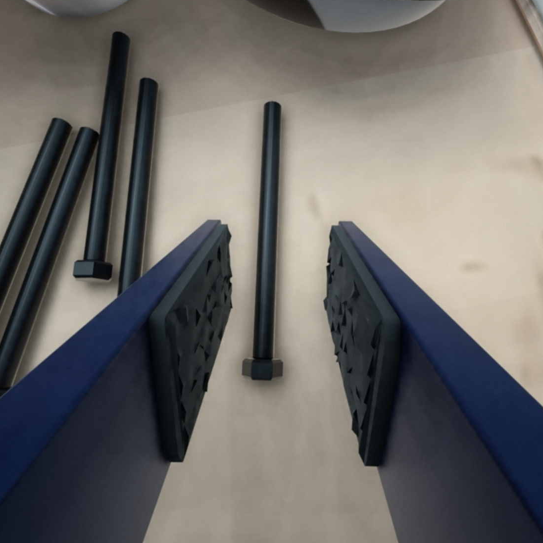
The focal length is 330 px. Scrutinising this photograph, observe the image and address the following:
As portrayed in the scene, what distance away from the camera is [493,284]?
0.116 metres

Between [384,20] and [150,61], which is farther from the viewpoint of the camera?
[150,61]

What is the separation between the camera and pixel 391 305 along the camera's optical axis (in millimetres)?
45

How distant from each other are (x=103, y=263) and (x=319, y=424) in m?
0.088

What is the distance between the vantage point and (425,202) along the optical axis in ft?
0.398

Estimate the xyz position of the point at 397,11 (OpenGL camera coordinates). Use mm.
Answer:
(43, 89, -110)

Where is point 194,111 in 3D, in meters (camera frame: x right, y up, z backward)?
(-0.030, 0.063, -0.130)

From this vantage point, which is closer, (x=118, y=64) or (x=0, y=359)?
(x=0, y=359)

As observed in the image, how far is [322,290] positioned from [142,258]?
63 millimetres

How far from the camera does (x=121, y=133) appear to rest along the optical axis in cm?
12.9

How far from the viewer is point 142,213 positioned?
0.382ft

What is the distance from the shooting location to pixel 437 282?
11.6 cm

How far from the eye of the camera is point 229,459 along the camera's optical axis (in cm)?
10.8

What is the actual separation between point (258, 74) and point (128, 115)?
0.177ft

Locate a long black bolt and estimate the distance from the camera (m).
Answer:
(269,211), 0.114 m

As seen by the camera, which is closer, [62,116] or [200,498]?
[200,498]

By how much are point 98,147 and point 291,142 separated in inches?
2.79

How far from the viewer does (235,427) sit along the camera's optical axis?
11.0cm
